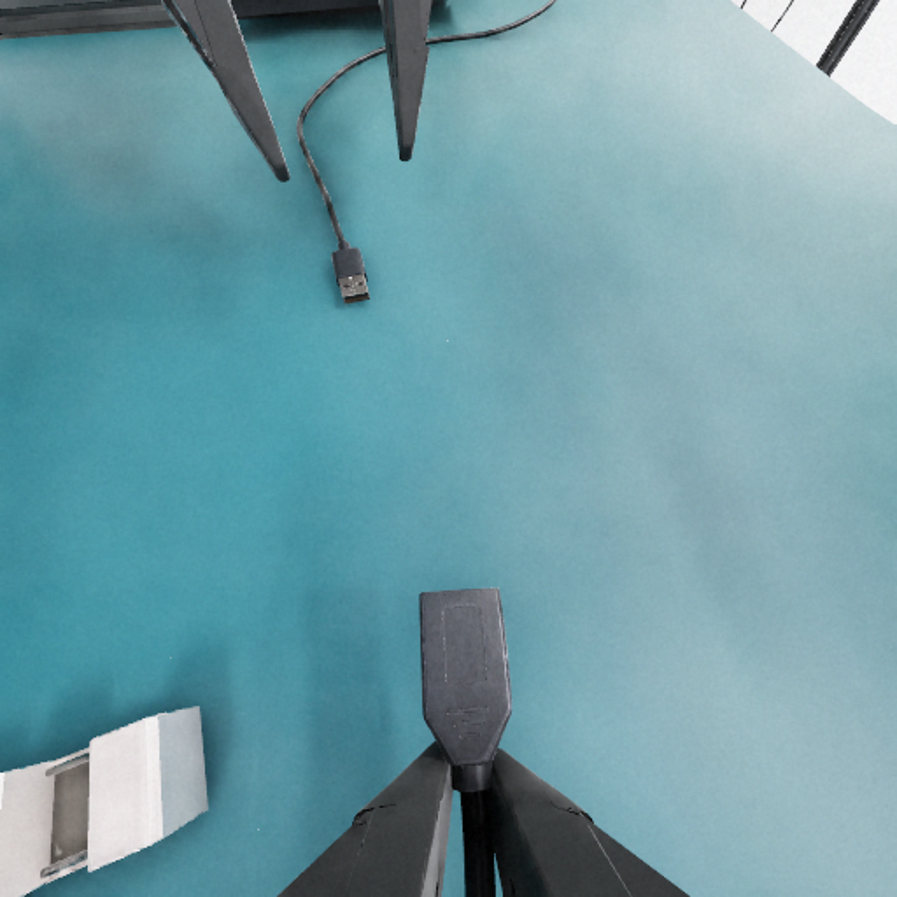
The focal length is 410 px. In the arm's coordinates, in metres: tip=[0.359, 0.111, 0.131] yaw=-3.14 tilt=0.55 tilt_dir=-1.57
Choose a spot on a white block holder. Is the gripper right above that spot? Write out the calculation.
White block holder: pixel (111, 783)
Where the gripper would land: (463, 736)
Offset right in the picture ~ -0.080 m
Offset up in the picture ~ -0.006 m
Picture right, in the arm's axes = (cos(yaw), sin(yaw)) = (cos(-3.14), sin(-3.14)) = (-1.000, -0.002)
Picture up, in the arm's axes = (-sin(yaw), cos(yaw)) = (0.002, -1.000)
Move = offset right * picture right + offset up * picture up = -0.080 * (-1.000, -0.002) + (-0.006) * (0.002, -1.000) = (0.080, 0.006) m
New position = tip + move = (0.359, 0.111) + (0.080, 0.006) = (0.439, 0.117) m
Length of the move = sqrt(0.080**2 + 0.006**2) = 0.080 m
Lined up (within 0.02 m)? 0.080 >= 0.02, so no
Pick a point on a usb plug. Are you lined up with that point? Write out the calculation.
Usb plug: pixel (353, 260)
Where the gripper would land: (463, 736)
Offset right in the picture ~ -0.050 m
Offset up in the picture ~ 0.186 m
Picture right, in the arm's axes = (cos(yaw), sin(yaw)) = (cos(-3.14), sin(-3.14)) = (-1.000, -0.002)
Picture up, in the arm's axes = (-sin(yaw), cos(yaw)) = (0.002, -1.000)
Move = offset right * picture right + offset up * picture up = -0.050 * (-1.000, -0.002) + 0.186 * (0.002, -1.000) = (0.050, -0.186) m
New position = tip + move = (0.359, 0.111) + (0.050, -0.186) = (0.409, -0.075) m
Length of the move = sqrt(0.050**2 + (-0.186)**2) = 0.193 m
Lined up (within 0.02 m)? 0.193 >= 0.02, so no
